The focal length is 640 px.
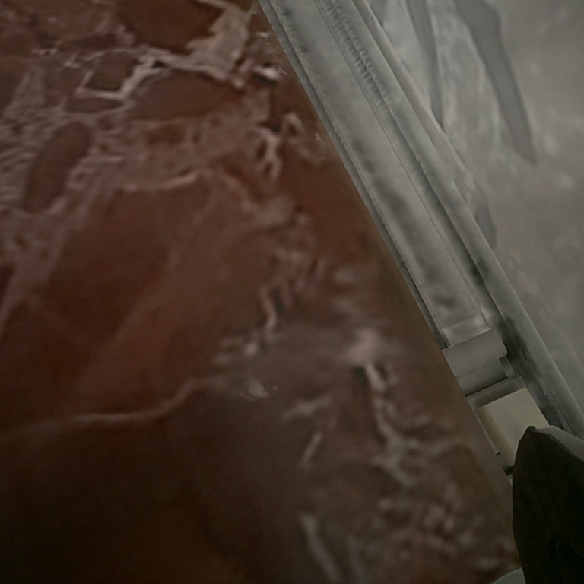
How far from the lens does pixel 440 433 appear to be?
0.210 metres

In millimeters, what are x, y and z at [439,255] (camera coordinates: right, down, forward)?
(64, -16, 278)

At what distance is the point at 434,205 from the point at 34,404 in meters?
0.191

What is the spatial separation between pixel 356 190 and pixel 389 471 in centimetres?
10.1

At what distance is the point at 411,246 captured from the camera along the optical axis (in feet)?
0.912

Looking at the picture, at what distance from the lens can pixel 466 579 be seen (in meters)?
0.195

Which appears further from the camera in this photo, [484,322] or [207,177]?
[484,322]

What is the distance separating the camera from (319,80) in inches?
11.89

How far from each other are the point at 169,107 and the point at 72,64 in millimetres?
40

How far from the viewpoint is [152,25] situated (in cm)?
25.1

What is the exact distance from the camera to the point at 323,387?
21.0 centimetres

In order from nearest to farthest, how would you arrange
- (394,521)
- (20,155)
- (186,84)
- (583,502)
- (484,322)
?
1. (583,502)
2. (394,521)
3. (20,155)
4. (186,84)
5. (484,322)

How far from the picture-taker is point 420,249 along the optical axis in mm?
278

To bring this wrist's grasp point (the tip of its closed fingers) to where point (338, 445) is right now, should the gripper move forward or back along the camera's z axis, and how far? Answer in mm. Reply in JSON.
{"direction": "forward", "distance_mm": 116}

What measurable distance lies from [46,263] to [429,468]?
14.1 centimetres

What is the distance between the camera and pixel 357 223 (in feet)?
0.765

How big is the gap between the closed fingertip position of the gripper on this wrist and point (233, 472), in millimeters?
113

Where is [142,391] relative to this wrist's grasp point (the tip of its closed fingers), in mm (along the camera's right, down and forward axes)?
(-34, 6, 113)

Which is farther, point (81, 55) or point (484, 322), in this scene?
point (484, 322)

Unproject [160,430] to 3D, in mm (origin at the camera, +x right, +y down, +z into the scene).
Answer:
(-41, 42, 198)

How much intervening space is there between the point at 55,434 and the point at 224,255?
78 mm

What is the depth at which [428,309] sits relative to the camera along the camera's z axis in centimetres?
27.0

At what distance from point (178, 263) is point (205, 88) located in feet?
0.239

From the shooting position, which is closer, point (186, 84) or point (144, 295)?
point (144, 295)

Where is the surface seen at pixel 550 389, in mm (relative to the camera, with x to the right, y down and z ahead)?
(106, 40, 264)

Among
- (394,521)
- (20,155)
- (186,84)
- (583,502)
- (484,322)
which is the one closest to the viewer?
(583,502)

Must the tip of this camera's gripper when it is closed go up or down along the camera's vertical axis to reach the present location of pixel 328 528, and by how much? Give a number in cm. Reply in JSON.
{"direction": "down", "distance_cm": 4.7}
